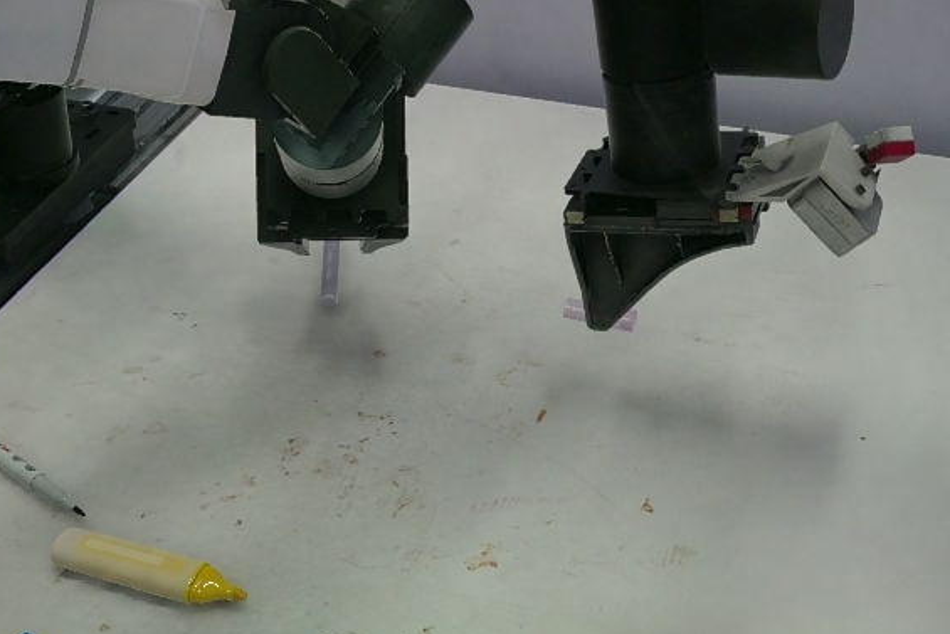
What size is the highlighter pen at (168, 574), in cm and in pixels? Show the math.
Actual size ≈ 10.4 cm
Opposite edges: (52, 543), (247, 596)
Size in pixels = √((247 - 52)² + (596 - 543)²) = 202 px
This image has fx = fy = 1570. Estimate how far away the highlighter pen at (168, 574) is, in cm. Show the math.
Depth = focal length × actual size / size in pixels = 1570 × 10.4 / 202 = 80.8 cm
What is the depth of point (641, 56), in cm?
77.5
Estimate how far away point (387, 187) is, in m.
0.888
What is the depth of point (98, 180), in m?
1.116
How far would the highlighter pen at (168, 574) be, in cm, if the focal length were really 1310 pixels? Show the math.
Depth = focal length × actual size / size in pixels = 1310 × 10.4 / 202 = 67.4 cm
